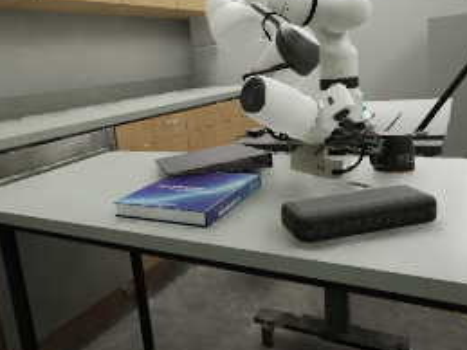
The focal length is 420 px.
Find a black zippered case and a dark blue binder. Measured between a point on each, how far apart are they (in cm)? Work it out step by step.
Black zippered case: pixel (350, 219), depth ≈ 61.0 cm
Dark blue binder: pixel (197, 166), depth ≈ 96.7 cm
Difference across the image ≈ 24.9 cm
Depth difference = 96.7 - 61.0 = 35.7 cm
Distance = √(difference across the image² + depth difference²) = √(24.9² + 35.7²) = 43.5 cm
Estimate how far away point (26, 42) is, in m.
2.03
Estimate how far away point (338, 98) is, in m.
0.78
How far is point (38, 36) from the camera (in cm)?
209.0
